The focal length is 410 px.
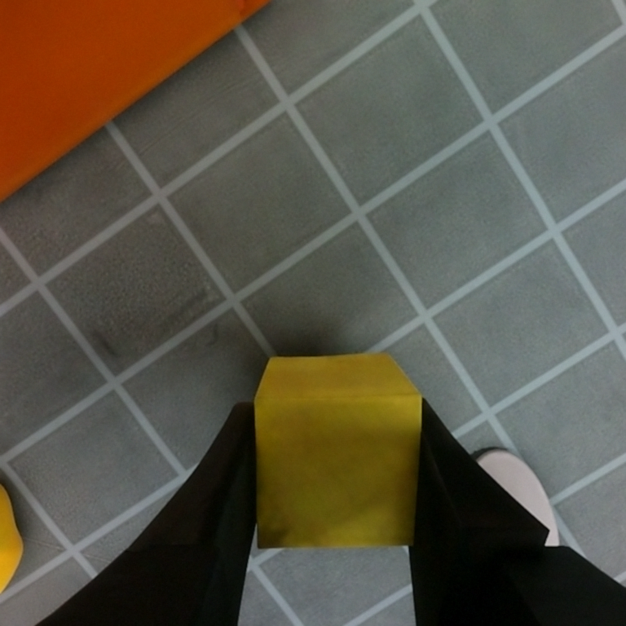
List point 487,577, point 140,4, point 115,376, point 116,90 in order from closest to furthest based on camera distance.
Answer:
1. point 487,577
2. point 140,4
3. point 116,90
4. point 115,376

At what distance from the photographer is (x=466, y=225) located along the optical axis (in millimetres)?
126

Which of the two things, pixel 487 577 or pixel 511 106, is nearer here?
pixel 487 577

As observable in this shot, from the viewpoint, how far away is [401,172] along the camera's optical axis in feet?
0.406

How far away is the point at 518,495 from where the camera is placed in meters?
0.128

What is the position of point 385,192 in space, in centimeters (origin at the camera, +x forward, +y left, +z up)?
(12.5, -2.2, 3.7)

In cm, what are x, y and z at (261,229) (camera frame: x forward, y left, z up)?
(12.6, 1.6, 2.6)

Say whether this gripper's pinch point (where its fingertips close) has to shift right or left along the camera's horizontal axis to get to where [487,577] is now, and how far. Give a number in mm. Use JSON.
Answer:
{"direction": "right", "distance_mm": 21}

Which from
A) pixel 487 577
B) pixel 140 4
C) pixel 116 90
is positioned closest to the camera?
pixel 487 577

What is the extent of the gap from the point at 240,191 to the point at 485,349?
92 millimetres

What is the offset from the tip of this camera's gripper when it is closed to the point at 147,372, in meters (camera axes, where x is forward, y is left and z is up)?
(0.025, 0.059, 0.010)

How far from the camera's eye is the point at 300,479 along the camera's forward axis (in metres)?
0.084

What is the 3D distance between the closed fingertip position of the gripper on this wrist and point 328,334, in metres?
0.032

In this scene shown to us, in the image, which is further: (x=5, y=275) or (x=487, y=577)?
(x=5, y=275)

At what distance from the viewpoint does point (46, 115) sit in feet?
0.328

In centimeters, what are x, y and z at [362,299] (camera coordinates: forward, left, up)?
(12.9, -1.6, 0.4)

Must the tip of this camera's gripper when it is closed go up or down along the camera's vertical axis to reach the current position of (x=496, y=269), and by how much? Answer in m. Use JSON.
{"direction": "up", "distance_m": 0.043}

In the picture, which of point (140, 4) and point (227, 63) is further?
point (227, 63)

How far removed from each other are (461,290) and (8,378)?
0.487ft

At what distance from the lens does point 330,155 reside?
0.123m

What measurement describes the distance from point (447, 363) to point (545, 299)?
3.7 centimetres

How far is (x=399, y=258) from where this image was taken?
127 millimetres

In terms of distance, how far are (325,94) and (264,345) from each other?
0.079 meters

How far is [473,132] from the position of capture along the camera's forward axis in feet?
0.402

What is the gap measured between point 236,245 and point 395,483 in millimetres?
81

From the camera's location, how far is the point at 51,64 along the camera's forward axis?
0.286 ft

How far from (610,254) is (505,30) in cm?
7.5
